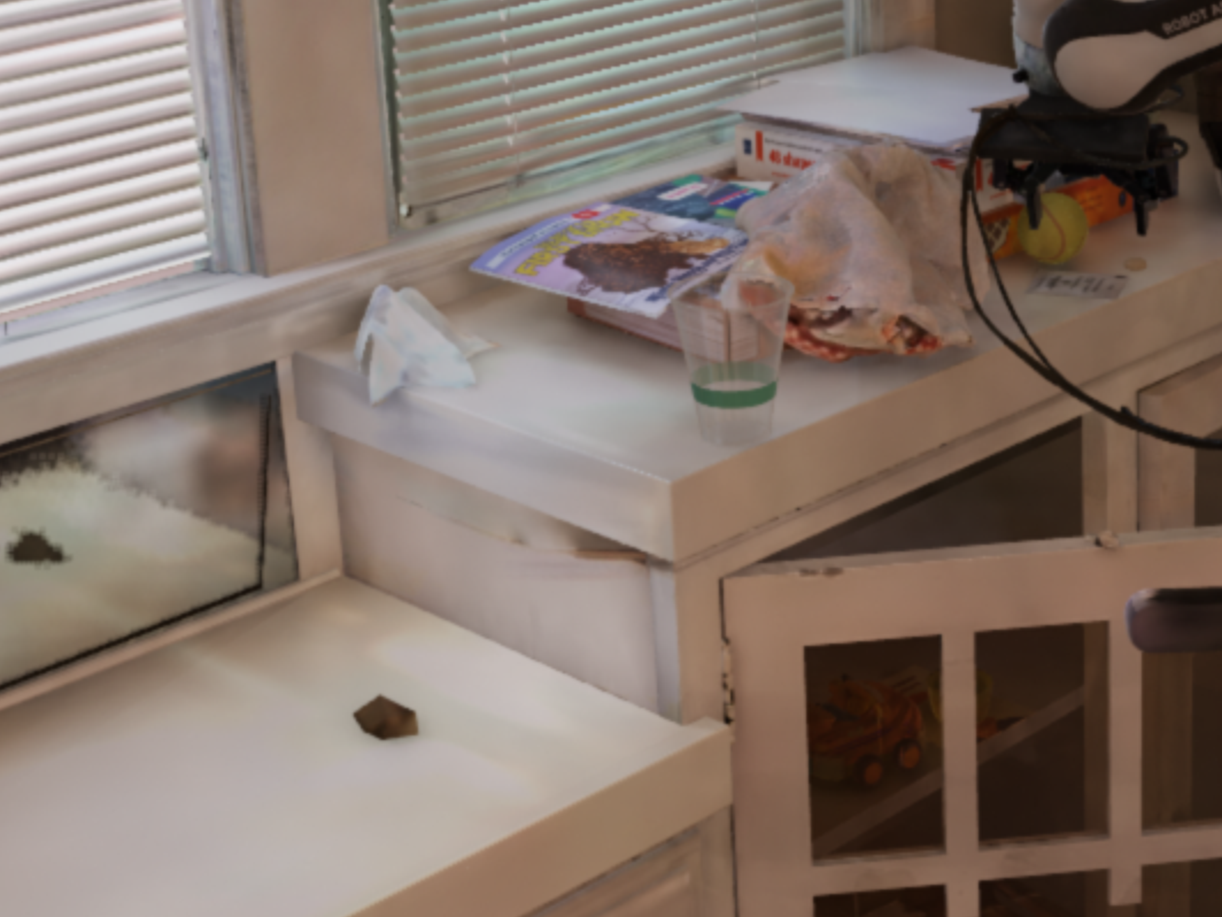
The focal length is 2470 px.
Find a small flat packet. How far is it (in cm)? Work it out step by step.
Pixel: (1073, 279)
Edges: (1031, 281), (1122, 288)
Span in pixels = sqrt((1122 - 1031)^2 + (288 - 281)^2) = 91 px
Real span ≈ 8.0 cm
Distance = focal length * real span / span in pixels = 2470 * 8.0 / 91 = 217.1 cm
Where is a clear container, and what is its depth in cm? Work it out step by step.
Pixel: (738, 407)
Edges: (730, 271), (730, 445)
Span in pixels = 445 - 271 = 174 px
Real span ≈ 13.2 cm
Distance = focal length * real span / span in pixels = 2470 * 13.2 / 174 = 187.4 cm
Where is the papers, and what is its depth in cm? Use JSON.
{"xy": [915, 93], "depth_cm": 233.6}
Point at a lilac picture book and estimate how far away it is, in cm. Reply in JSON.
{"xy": [639, 249], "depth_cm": 207.5}
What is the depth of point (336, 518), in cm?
212.9
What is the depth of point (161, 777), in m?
1.799
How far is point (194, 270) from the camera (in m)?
2.049
